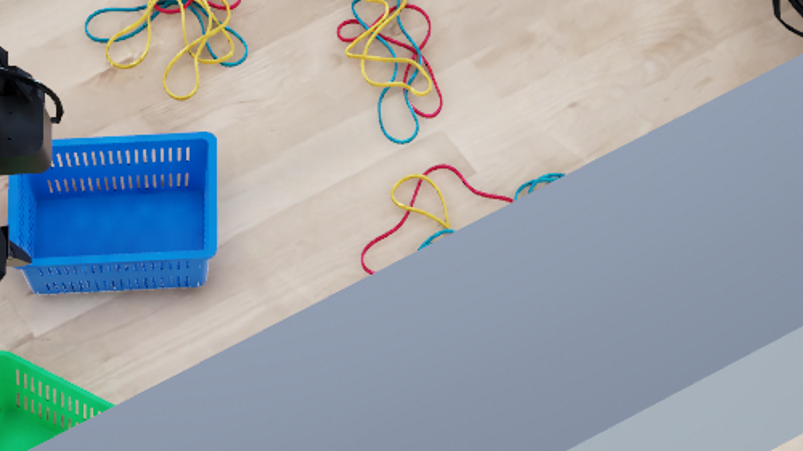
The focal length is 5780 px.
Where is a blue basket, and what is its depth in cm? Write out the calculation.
Position in the image: (116, 247)
Edges: (8, 218), (216, 208)
Span in the image = sqrt((216 - 8)^2 + (218 - 208)^2) = 208 px
Actual span ≈ 15.4 cm
Distance = focal length * actual span / span in the image = 5780 * 15.4 / 208 = 427.9 cm
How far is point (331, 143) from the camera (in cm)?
434.5
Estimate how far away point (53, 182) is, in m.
4.315
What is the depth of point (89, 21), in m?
4.434
